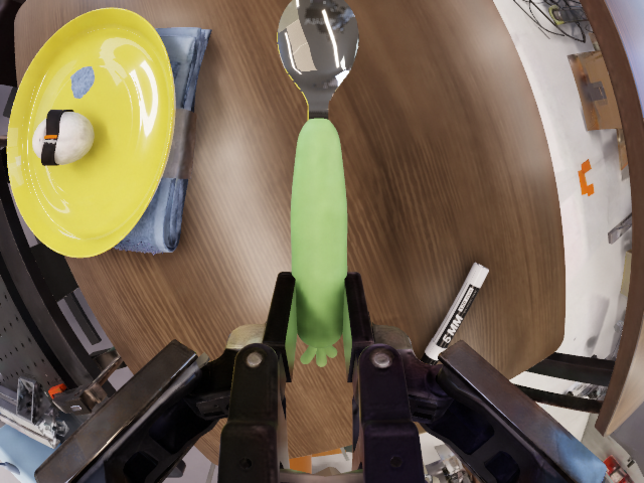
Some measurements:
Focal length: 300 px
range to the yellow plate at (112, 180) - 0.166 metres
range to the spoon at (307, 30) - 0.096 metres
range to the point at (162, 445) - 0.064 metres
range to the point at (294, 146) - 0.193 metres
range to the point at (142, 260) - 0.211 metres
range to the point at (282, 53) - 0.097 metres
